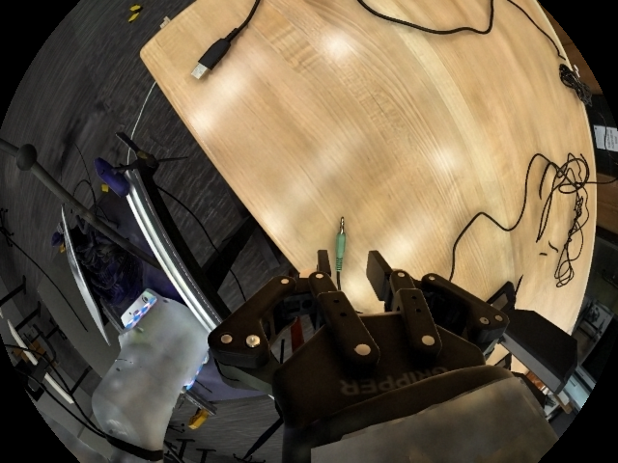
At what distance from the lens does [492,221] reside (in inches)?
7.62

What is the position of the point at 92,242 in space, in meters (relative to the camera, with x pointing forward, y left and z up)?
(0.274, 0.398, -0.020)

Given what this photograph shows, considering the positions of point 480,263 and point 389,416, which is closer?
point 389,416

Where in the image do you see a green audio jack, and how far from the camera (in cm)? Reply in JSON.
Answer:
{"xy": [339, 260], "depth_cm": 20.0}

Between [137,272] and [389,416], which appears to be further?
[137,272]

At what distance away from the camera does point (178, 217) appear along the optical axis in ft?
3.824

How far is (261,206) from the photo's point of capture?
7.44 inches

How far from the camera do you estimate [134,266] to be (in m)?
0.308

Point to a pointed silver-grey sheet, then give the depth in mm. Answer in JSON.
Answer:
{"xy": [72, 258], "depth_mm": 260}

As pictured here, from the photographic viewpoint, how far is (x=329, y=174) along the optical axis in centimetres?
18.1

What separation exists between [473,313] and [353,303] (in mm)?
150

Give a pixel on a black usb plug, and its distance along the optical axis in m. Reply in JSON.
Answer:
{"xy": [223, 47], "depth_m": 0.135}

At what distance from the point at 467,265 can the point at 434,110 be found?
174mm

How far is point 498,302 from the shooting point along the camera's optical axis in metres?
0.237

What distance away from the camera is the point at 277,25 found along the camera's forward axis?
0.136m

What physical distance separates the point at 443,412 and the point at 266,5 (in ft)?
0.872

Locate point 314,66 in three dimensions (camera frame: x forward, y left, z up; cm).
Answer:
(15.1, -0.4, 13.7)

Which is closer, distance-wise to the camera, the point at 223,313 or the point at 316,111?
the point at 316,111

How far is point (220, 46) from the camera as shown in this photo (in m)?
0.134

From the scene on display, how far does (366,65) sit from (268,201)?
148 millimetres
